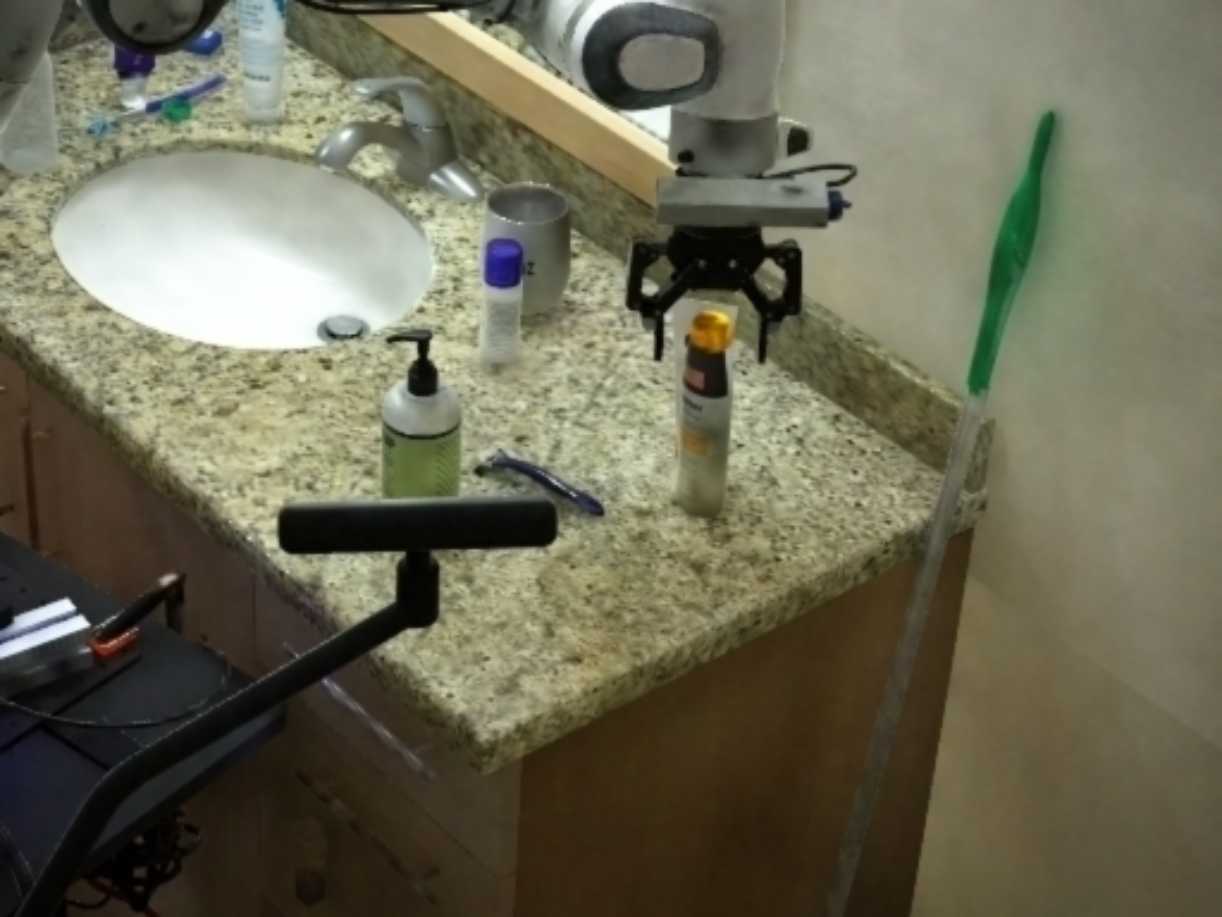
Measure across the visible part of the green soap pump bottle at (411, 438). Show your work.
Physical size ≈ 6.6 cm
Edges: (381, 438), (460, 438)
Size in pixels = 460 - 381 = 79 px
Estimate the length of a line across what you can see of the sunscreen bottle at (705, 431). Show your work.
Physical size ≈ 4.6 cm
Edges: (677, 430), (730, 433)
Size in pixels = √((730 - 677)² + (433 - 430)²) = 53 px
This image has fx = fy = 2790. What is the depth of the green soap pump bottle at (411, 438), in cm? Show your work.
Distance = focal length × physical size / size in pixels = 2790 × 6.6 / 79 = 233.1 cm
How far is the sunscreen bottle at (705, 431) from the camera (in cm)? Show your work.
Distance = focal length × physical size / size in pixels = 2790 × 4.6 / 53 = 242.2 cm
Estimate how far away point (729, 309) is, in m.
2.394
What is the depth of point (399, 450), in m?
2.330
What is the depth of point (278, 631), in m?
2.449
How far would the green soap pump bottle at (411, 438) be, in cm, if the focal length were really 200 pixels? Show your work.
Distance = focal length × physical size / size in pixels = 200 × 6.6 / 79 = 16.7 cm
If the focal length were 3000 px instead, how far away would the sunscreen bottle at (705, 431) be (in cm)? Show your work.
Distance = focal length × physical size / size in pixels = 3000 × 4.6 / 53 = 260.4 cm
